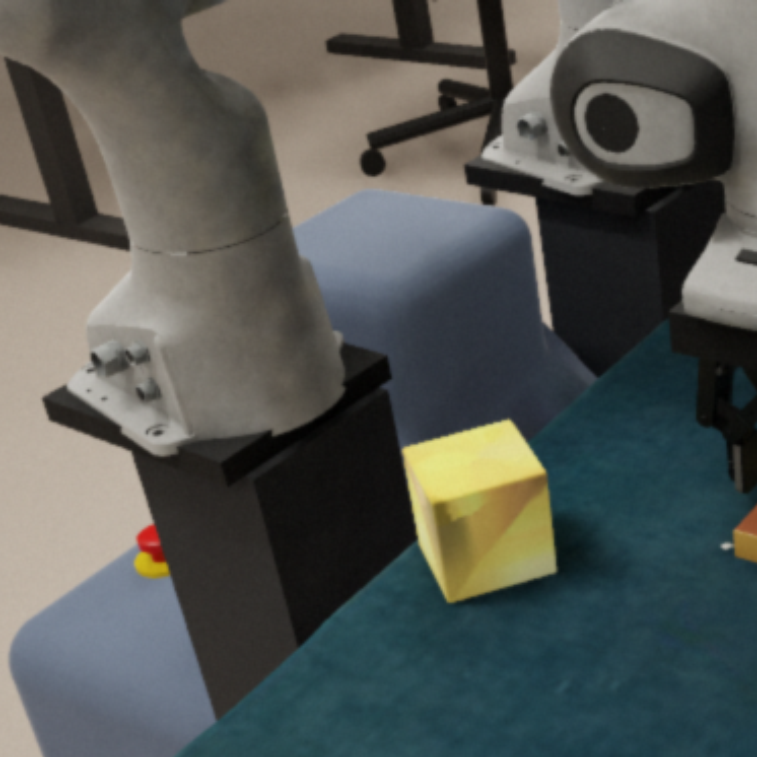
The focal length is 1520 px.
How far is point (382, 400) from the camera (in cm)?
114.9
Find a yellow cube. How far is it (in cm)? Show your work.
Position in the image: (500, 475)
Edge pixels: (462, 432), (504, 586)
Size in pixels = sqrt((504 - 462)^2 + (586 - 432)^2) = 160 px
True size ≈ 9.8 cm
Depth = focal length * true size / size in pixels = 1520 * 9.8 / 160 = 93.1 cm
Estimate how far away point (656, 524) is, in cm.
96.3
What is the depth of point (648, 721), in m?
0.81
